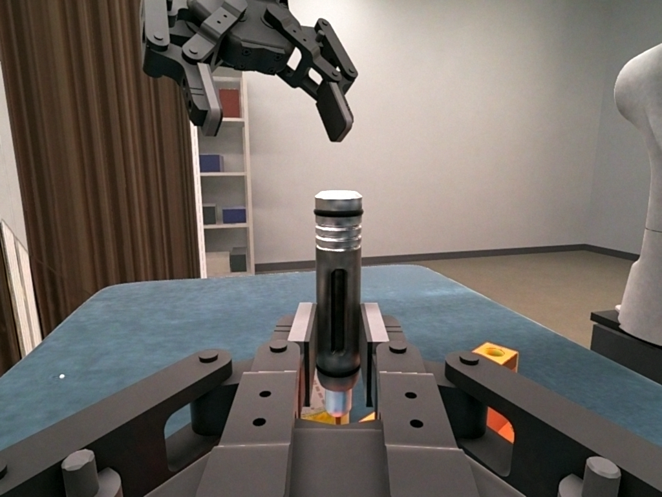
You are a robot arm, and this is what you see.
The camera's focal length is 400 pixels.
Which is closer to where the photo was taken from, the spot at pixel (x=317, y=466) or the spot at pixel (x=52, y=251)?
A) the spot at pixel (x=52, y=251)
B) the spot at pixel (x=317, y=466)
B)
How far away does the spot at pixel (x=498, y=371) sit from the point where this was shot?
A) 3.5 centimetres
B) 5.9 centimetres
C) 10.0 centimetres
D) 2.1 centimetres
C)
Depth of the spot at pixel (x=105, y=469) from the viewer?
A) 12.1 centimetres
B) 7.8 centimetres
B)
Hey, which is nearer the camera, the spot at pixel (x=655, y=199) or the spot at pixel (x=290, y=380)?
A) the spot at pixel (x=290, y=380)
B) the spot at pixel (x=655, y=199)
A)
